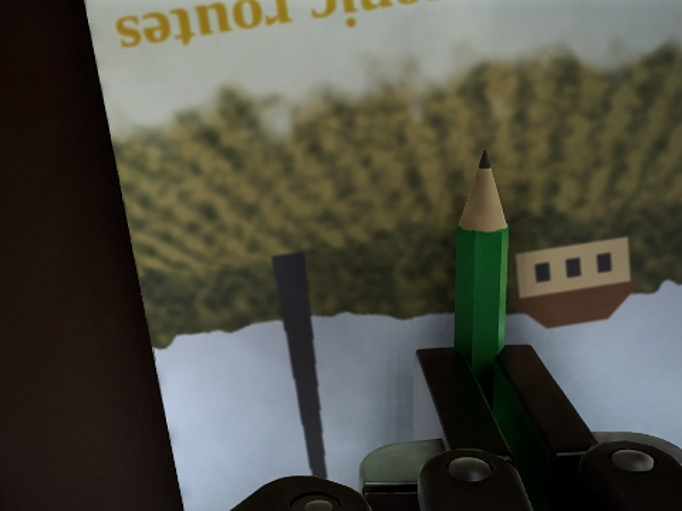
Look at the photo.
The depth of the green writing utensil at [483, 242] is 16.0 cm.
The depth of the surface at [70, 139] is 17.9 cm.
The depth of the surface at [67, 190] is 18.1 cm.
The depth of the surface at [145, 172] is 16.7 cm.
The depth of the surface at [110, 504] is 19.9 cm.
